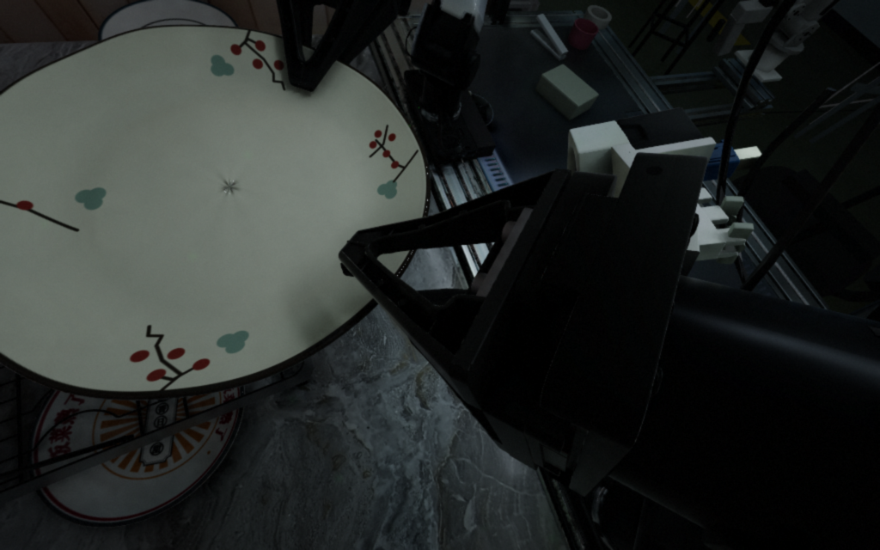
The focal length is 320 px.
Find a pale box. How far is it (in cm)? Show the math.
Location: (575, 97)
Edge pixels: (544, 73), (587, 109)
Size in pixels = √((587 - 544)² + (109 - 73)²) = 56 px
True size ≈ 11.1 cm
Distance = focal length × true size / size in pixels = 320 × 11.1 / 56 = 63.4 cm
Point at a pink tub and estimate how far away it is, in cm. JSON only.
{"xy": [578, 35], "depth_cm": 71.9}
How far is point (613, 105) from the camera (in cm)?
68.1
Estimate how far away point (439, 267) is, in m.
0.46
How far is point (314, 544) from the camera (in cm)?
31.5
